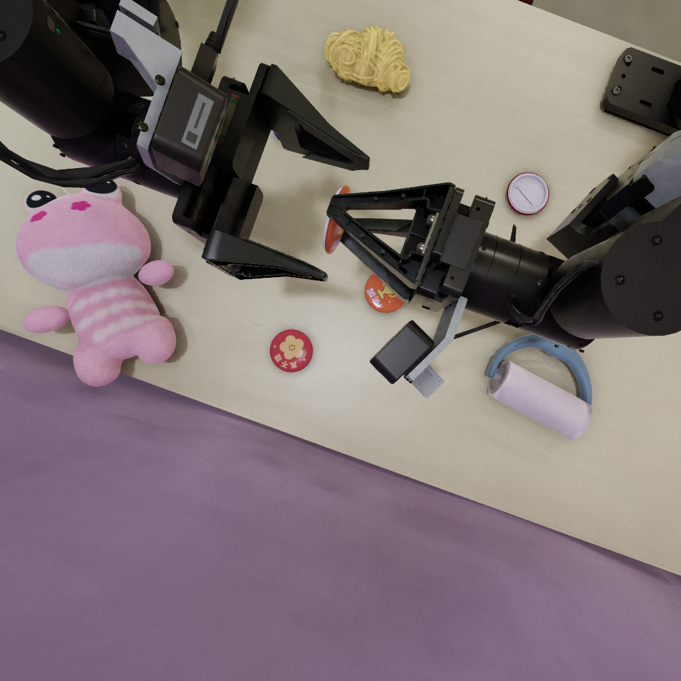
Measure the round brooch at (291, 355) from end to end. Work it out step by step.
Actual size ≈ 5.0 cm
Opposite edges: (291, 329), (291, 372)
Size in pixels = 372 − 329 = 43 px
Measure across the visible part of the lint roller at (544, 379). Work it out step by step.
Actual size ≈ 12.2 cm
Opposite edges: (496, 352), (591, 405)
Size in pixels = √((591 − 496)² + (405 − 352)²) = 109 px
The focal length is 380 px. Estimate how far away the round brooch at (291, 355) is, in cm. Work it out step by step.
Distance = focal length × actual size / size in pixels = 380 × 5.0 / 43 = 44.2 cm
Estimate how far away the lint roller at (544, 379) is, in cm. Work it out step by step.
Distance = focal length × actual size / size in pixels = 380 × 12.2 / 109 = 42.5 cm
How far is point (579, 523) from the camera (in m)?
0.46
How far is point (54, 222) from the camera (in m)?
0.37
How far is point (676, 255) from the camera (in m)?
0.19
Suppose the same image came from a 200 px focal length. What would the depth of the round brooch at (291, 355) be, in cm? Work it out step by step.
Distance = focal length × actual size / size in pixels = 200 × 5.0 / 43 = 23.3 cm
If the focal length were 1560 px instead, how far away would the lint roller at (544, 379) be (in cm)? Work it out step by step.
Distance = focal length × actual size / size in pixels = 1560 × 12.2 / 109 = 174.6 cm
